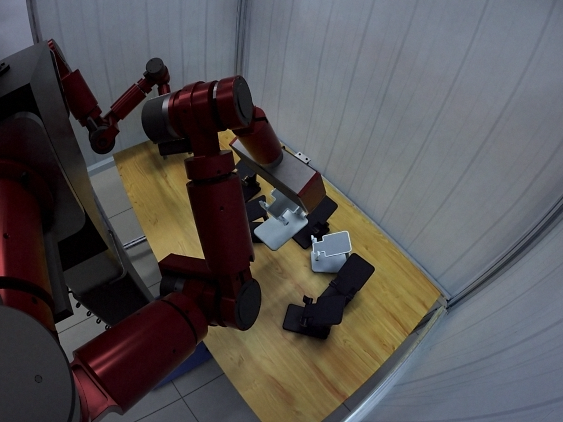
Question: Which object lies further away from the lens, the black phone stand at [319, 320] or the surface at [253, 270]? Use a full sentence.
Answer: Ranking the black phone stand at [319, 320] and the surface at [253, 270] by depth, the farther comes out as the surface at [253, 270].

Question: The surface at [208, 149] closer than 22 inches to the lens?
Answer: yes

Question: How far away does the surface at [221, 318] sit from the point where this was shot, in inches? Round it. Use a full sentence.
Answer: Looking through the camera, the surface at [221, 318] is about 14 inches away.

Question: Report the depth value at the surface at [165, 279]. In inches, please. Round it. Use a full sentence.
Answer: The surface at [165, 279] has a depth from the camera of 16 inches.

Question: Tell me the distance from the viewpoint to the surface at [26, 160]. In inches, please. Round it. Use a full sentence.
Answer: The distance between the lens and the surface at [26, 160] is 8 inches.

Question: Which is at a greater distance from the camera, the surface at [319, 200] or the surface at [366, 240]? Use a full sentence.
Answer: Looking at the surface at [319, 200] and the surface at [366, 240], the one further back is the surface at [366, 240].

